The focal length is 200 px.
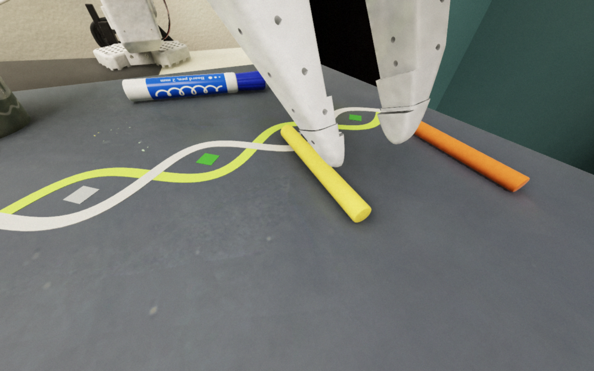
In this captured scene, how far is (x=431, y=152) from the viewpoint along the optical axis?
0.439ft

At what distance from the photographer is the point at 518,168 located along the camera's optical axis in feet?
0.41

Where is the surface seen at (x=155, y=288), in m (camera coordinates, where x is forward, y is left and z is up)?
(0.069, 0.048, -0.035)

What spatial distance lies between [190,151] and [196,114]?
5.4 centimetres

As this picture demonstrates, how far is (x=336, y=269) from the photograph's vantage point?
7.5 centimetres

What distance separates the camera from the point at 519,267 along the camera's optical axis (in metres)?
0.08

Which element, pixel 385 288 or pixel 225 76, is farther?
pixel 225 76

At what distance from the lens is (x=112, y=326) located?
6.1cm

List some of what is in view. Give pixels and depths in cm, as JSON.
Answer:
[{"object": "yellow chalk stick", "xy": [357, 208], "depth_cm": 8.5}, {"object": "blue white marker", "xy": [144, 87], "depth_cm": 16.8}, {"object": "orange chalk stick", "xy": [469, 156], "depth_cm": 11.9}]

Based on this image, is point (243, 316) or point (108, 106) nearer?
point (243, 316)

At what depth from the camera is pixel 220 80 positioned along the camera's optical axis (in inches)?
7.25

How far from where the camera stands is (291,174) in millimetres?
113

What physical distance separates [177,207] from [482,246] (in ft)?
0.44

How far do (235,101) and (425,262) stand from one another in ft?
0.60

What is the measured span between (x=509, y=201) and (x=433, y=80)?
0.09 metres

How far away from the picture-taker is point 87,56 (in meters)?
0.34

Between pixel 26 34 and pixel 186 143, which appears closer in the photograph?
pixel 186 143

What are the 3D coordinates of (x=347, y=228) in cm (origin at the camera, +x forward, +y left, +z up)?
(8.8, -2.2, -1.9)
